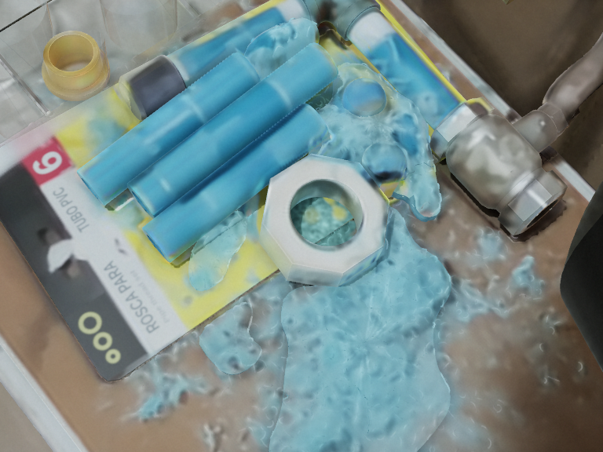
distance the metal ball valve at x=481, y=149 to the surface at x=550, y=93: 0.054 metres.
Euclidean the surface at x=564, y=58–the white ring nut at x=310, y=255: 0.201 metres.
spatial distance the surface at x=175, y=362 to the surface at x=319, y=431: 0.073 metres.
